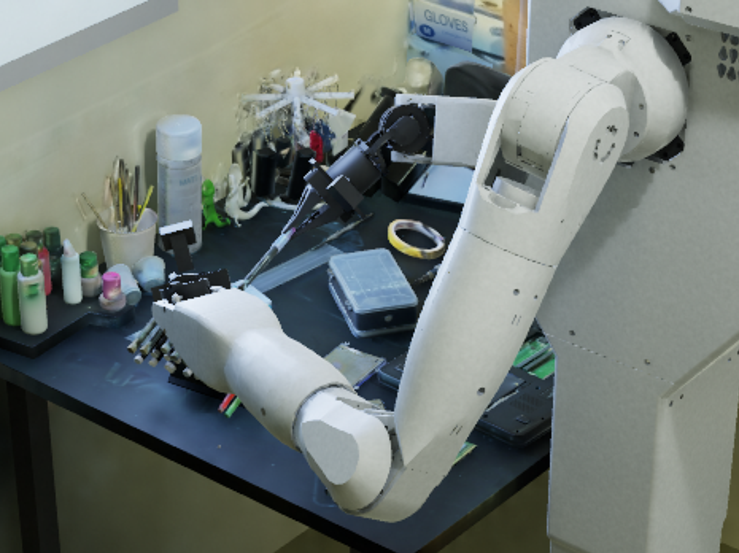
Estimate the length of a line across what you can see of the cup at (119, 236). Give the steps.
Physical size ≈ 7.8 cm
Opposite edges: (100, 235), (153, 239)
Apparent size = √((153 - 100)² + (239 - 235)²) = 53 px
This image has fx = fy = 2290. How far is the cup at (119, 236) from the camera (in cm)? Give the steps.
Distance from the camera = focal length × physical size / apparent size = 2290 × 7.8 / 53 = 337.0 cm
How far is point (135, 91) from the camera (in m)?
3.358
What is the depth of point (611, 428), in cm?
271.5
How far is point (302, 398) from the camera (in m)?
2.581
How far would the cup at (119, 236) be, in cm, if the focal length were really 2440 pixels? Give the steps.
Distance from the camera = focal length × physical size / apparent size = 2440 × 7.8 / 53 = 359.1 cm
